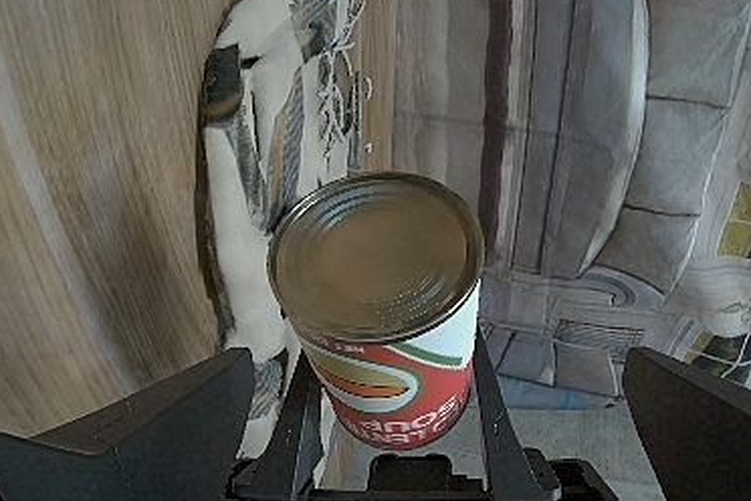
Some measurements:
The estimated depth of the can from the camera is 149mm.
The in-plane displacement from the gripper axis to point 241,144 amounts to 111mm to the left and 37mm up.
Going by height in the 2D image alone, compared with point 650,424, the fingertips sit higher.
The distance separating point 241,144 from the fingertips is 241mm.
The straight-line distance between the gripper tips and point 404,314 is 32mm.
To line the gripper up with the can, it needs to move 16mm to the left.
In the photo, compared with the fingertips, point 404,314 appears higher.
